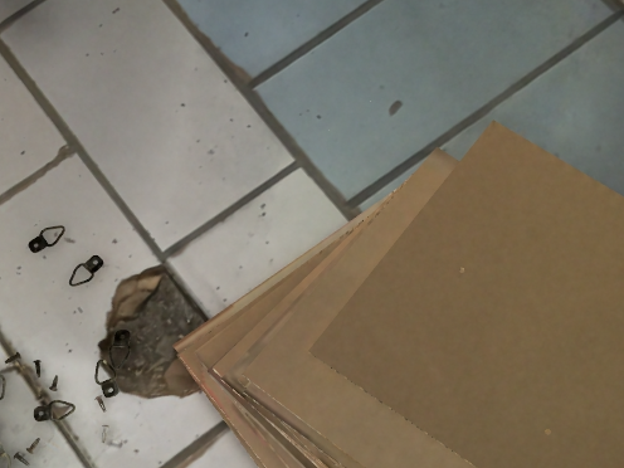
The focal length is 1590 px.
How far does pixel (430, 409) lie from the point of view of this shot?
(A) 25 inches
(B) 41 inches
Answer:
(B) 41 inches
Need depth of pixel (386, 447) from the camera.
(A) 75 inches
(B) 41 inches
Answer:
(B) 41 inches
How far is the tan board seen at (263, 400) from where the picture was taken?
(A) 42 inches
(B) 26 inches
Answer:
(A) 42 inches
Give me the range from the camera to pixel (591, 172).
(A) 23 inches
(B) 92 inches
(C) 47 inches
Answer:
(C) 47 inches
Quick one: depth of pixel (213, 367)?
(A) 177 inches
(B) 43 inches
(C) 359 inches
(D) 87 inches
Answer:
(B) 43 inches
